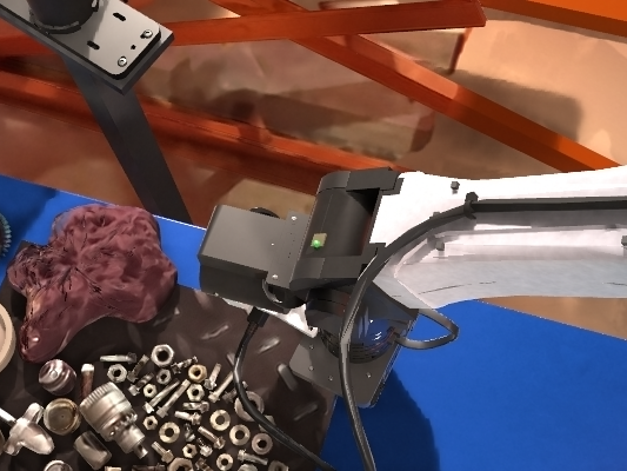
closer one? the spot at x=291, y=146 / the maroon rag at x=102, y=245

the maroon rag at x=102, y=245

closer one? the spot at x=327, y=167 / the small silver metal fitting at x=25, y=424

the small silver metal fitting at x=25, y=424

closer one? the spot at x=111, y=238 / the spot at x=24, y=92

the spot at x=111, y=238

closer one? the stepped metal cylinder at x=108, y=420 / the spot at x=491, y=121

the stepped metal cylinder at x=108, y=420

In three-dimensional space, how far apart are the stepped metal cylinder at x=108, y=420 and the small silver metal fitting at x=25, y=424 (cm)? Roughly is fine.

roughly 7cm

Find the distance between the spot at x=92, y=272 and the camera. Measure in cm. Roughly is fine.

roughly 74cm

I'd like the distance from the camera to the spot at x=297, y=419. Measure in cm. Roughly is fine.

roughly 73cm

